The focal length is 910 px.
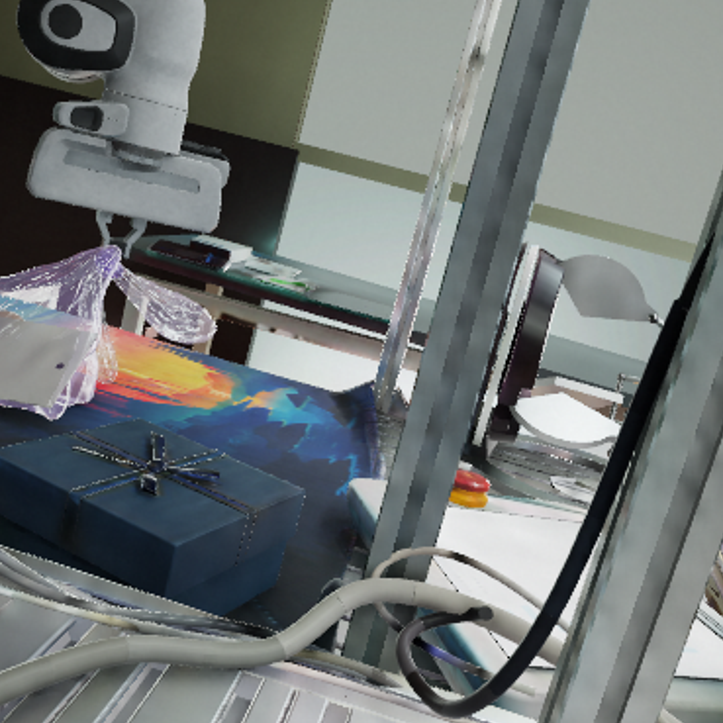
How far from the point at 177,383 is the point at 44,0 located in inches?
17.52

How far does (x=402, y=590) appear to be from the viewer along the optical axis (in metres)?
0.43

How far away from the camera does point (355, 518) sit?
2.489 feet

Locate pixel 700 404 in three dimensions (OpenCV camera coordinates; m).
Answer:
(0.103, 0.013, 0.279)

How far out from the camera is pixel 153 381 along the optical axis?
1.07m

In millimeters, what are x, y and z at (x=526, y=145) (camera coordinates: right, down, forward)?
(72, -94, 398)

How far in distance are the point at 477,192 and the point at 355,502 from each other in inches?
16.00

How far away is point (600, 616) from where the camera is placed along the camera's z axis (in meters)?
0.30

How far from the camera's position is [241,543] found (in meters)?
0.57

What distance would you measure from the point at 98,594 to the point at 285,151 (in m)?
2.16

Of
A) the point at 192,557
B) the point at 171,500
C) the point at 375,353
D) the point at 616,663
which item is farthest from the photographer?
the point at 375,353

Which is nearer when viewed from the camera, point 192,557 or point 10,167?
point 192,557

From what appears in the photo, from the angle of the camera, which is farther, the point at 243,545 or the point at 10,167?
the point at 10,167

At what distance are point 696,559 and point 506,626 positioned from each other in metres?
0.15

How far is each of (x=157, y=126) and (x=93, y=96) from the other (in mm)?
1781

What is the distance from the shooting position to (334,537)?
0.76 m

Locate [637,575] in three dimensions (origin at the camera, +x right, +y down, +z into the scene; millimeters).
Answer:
(87, 68, 291)

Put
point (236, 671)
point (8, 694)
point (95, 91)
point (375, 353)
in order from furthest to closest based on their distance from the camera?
point (95, 91)
point (375, 353)
point (236, 671)
point (8, 694)

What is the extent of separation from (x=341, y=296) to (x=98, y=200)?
1169 mm

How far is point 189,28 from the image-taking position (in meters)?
0.91

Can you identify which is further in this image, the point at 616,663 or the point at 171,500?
the point at 171,500

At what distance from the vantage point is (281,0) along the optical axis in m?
2.42

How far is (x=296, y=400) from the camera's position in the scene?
1152 mm
